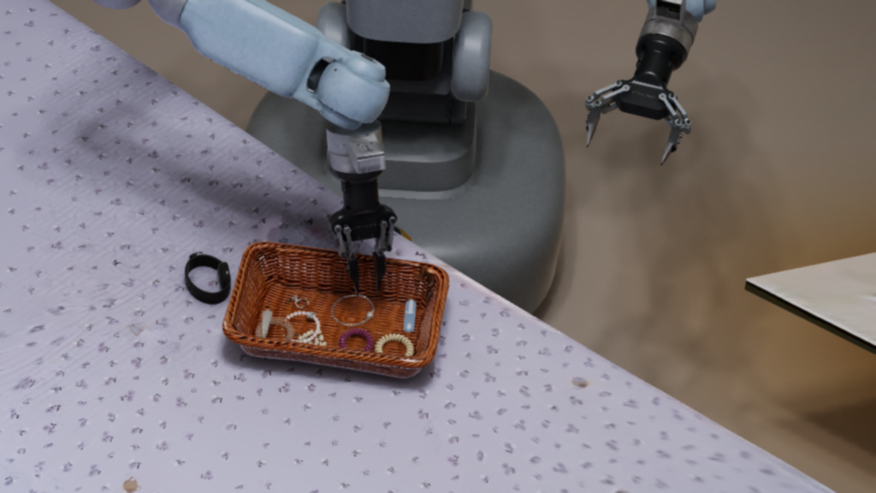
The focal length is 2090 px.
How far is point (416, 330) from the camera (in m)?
2.958
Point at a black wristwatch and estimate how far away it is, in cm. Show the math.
Pixel: (205, 259)
Opposite edges: (184, 269), (230, 289)
Apparent size = √((230 - 184)² + (289 - 269)²) = 50 px
True size ≈ 7.2 cm
Distance from the camera = focal length · true size / apparent size = 2090 · 7.2 / 50 = 301.0 cm
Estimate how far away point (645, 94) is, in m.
2.900
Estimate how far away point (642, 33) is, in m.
2.946
